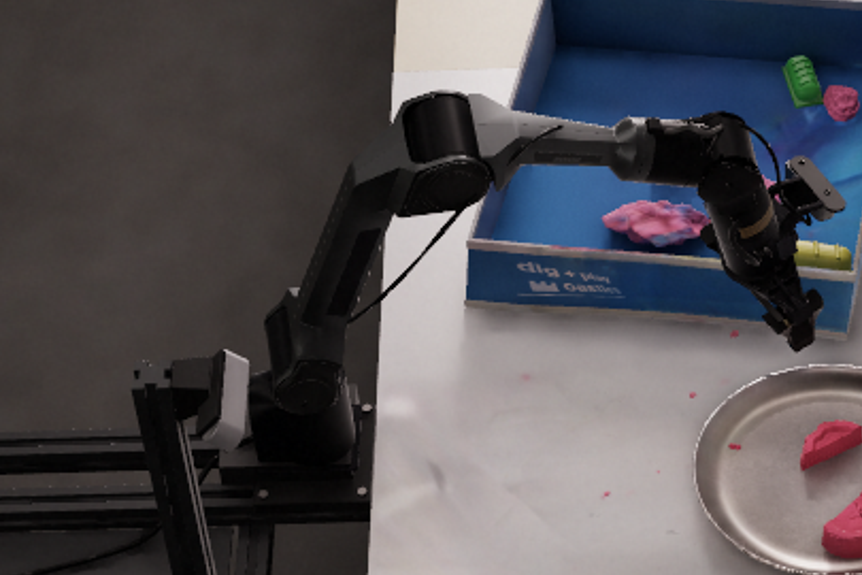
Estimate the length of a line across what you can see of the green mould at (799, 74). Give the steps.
Physical span ≈ 5.8 cm
Opposite edges: (793, 57), (810, 106)
Span in pixels = √((810 - 793)² + (106 - 57)²) = 52 px
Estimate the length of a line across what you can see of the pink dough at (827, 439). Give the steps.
Physical span ≈ 6.0 cm
Opposite edges: (802, 451), (858, 426)
Span in pixels = √((858 - 802)² + (451 - 426)²) = 61 px
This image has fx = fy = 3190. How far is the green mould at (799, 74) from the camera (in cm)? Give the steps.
Distance from the camera = focal length × physical span / span in pixels = 3190 × 5.8 / 52 = 355.8 cm
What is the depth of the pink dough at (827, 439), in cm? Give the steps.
Distance from the camera = focal length × physical span / span in pixels = 3190 × 6.0 / 61 = 313.8 cm
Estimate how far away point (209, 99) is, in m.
4.525
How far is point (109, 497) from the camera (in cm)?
305.4
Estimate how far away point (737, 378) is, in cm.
310.7
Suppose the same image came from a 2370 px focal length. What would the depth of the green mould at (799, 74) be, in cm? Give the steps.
Distance from the camera = focal length × physical span / span in pixels = 2370 × 5.8 / 52 = 264.3 cm
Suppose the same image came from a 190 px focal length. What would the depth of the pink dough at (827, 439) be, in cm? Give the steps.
Distance from the camera = focal length × physical span / span in pixels = 190 × 6.0 / 61 = 18.7 cm
